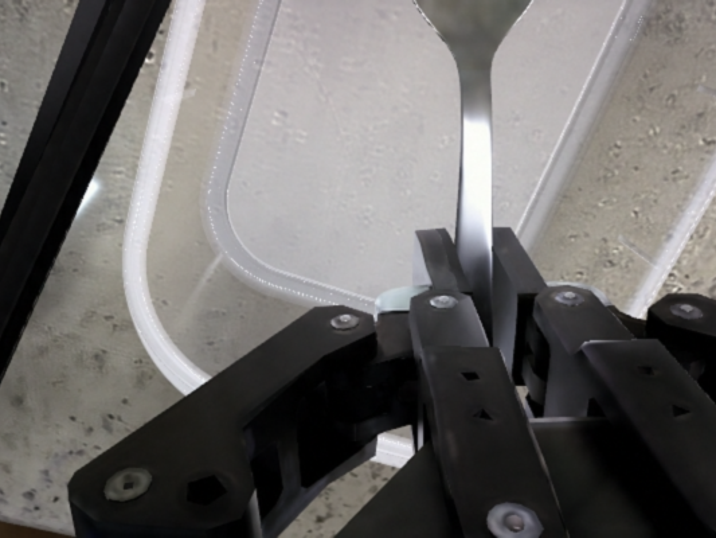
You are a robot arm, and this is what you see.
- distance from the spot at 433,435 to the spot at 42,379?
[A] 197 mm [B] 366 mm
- A
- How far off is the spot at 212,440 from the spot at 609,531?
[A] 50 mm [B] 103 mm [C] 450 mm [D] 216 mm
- A
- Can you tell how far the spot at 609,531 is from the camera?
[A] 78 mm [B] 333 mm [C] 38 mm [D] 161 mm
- A
